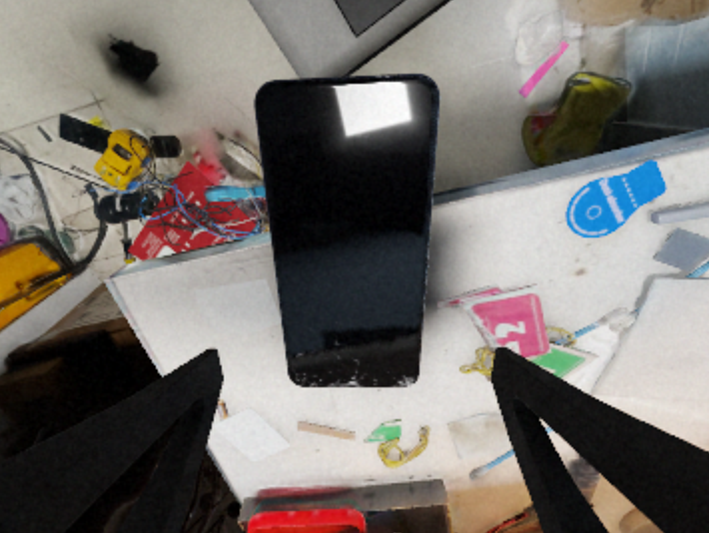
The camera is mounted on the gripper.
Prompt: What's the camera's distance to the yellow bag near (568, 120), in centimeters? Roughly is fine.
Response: 82 centimeters

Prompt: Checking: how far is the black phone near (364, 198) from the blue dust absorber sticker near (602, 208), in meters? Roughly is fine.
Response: 0.11 meters

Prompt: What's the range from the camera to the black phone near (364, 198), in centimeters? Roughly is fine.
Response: 15 centimeters

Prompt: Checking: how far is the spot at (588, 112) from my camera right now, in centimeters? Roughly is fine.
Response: 81 centimeters

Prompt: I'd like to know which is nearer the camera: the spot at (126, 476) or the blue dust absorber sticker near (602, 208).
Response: The blue dust absorber sticker near (602, 208)

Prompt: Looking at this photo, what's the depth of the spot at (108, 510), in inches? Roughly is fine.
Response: 30 inches

